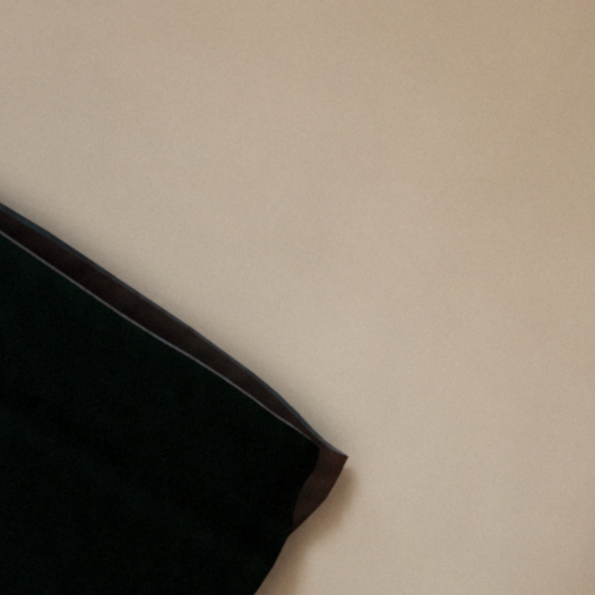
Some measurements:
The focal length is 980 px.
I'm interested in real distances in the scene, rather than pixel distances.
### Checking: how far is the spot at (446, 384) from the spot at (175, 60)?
Approx. 6.6 cm

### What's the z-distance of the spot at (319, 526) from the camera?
Approx. 16.0 cm

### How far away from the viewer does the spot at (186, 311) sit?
Approx. 14.8 cm

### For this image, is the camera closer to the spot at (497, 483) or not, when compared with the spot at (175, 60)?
No

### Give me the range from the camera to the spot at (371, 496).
Approx. 16.1 cm

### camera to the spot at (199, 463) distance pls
Approx. 14.3 cm

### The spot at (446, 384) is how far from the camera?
Approx. 15.9 cm

